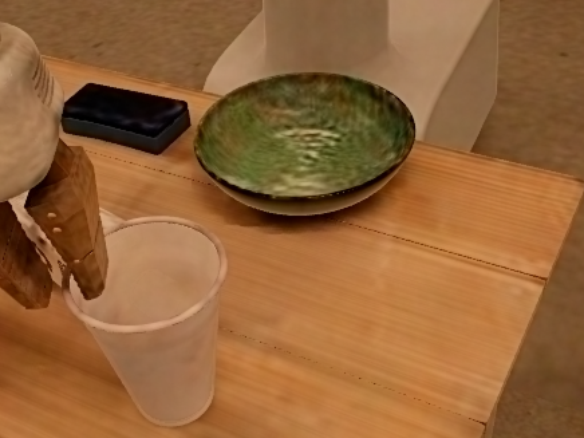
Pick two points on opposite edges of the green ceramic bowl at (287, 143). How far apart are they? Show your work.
Physical span ≈ 20.0 cm
Edge pixels: (193, 143), (413, 143)
Apparent span = 413 - 193 = 220 px
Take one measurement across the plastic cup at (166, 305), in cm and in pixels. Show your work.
Physical span ≈ 12.4 cm
Edge pixels: (111, 226), (215, 377)
Apparent span = sqrt((215 - 111)^2 + (377 - 226)^2) = 183 px
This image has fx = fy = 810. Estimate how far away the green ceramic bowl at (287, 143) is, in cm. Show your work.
Depth = focal length * physical span / apparent span = 810 * 20.0 / 220 = 73.6 cm
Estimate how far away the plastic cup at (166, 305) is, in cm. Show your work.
Depth = focal length * physical span / apparent span = 810 * 12.4 / 183 = 54.9 cm
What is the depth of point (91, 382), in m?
0.604
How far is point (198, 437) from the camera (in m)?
0.560
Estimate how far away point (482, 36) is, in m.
1.289
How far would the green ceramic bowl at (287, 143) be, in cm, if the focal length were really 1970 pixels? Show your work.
Depth = focal length * physical span / apparent span = 1970 * 20.0 / 220 = 179.1 cm
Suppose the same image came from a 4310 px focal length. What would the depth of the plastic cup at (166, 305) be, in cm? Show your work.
Depth = focal length * physical span / apparent span = 4310 * 12.4 / 183 = 292.0 cm
